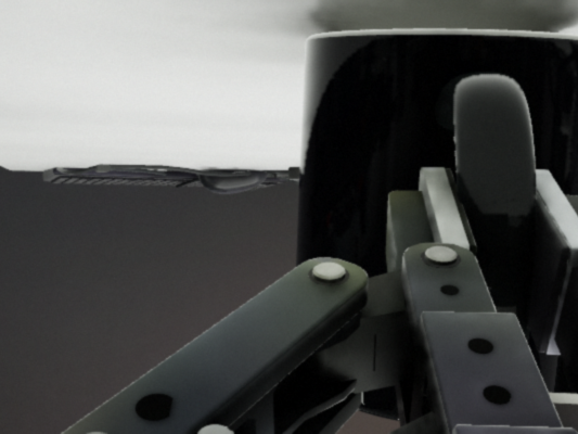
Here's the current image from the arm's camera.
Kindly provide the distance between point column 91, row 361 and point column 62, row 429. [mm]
Approx. 188 millimetres

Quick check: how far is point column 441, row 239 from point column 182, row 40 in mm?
Approx. 147 millimetres

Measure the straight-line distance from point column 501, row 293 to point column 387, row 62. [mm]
Approx. 66 millimetres

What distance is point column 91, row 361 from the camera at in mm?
Approx. 1985 millimetres

